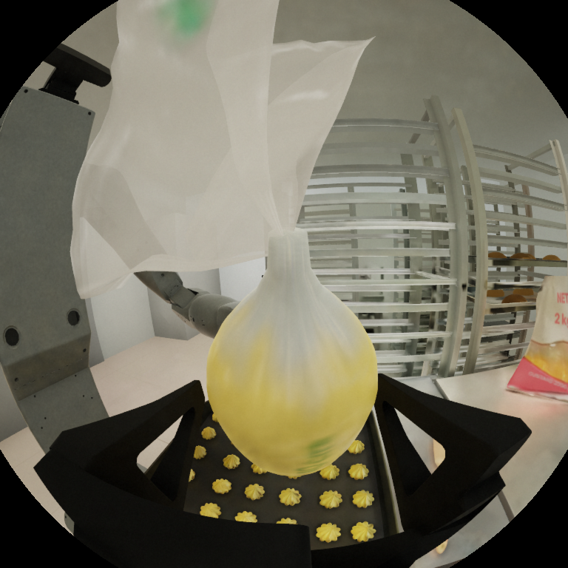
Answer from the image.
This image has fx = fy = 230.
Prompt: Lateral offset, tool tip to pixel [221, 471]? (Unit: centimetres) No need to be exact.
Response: 11cm to the left

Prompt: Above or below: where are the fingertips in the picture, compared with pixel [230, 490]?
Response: above

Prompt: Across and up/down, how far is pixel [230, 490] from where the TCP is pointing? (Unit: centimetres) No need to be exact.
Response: 9cm to the left and 32cm down

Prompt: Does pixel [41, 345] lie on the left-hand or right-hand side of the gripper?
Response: left

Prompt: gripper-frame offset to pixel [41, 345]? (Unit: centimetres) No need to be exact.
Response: 35cm to the left, 6cm down and 6cm forward

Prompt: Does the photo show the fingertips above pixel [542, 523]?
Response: yes

